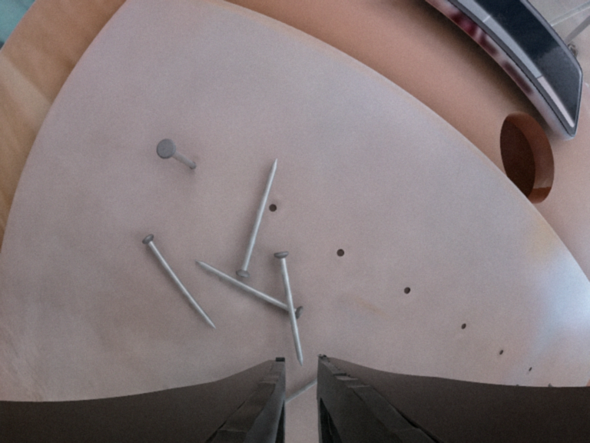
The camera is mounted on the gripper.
I want to know how far the silver nail at (287, 294) is from the camera.
Looks like 82 millimeters.
Need depth of the black phone at (520, 52) from the camera.
It's about 86 millimeters away.
What's the distance to pixel (558, 110) from the camera position?
Close to 88 millimeters.
